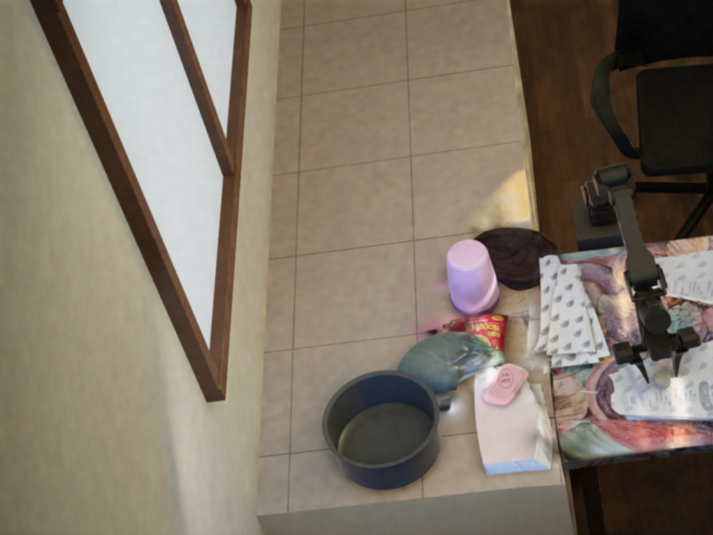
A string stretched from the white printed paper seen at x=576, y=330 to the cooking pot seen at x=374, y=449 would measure 0.54 metres.
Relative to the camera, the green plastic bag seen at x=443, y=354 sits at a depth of 3.52 metres.
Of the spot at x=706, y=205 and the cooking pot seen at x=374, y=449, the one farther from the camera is the spot at x=706, y=205.
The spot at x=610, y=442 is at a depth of 3.38 metres.
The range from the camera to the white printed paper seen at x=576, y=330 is 3.56 metres.
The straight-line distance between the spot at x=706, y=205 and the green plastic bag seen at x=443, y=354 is 1.41 metres.
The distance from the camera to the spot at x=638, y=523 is 4.06 metres.
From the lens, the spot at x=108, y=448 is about 2.46 metres away.
